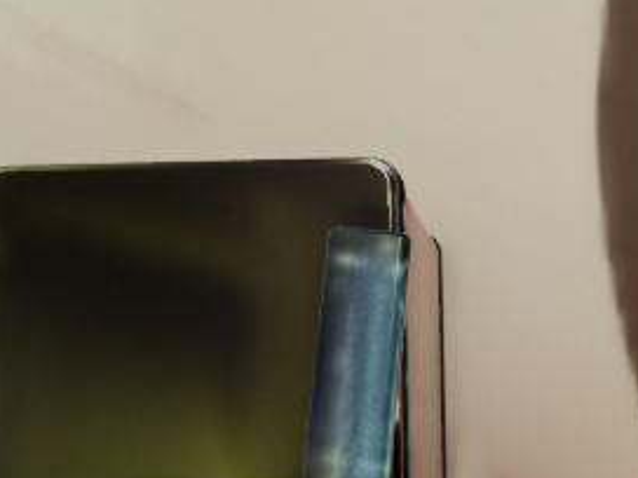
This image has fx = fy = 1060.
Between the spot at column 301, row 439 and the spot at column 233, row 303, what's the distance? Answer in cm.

About 3.2 cm

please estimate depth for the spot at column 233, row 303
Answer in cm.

About 23.4 cm

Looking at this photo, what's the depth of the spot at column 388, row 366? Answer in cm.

About 21.7 cm

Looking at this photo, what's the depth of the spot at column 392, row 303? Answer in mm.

About 218 mm

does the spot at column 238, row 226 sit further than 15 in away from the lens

Nope

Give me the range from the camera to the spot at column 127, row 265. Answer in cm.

About 23.8 cm

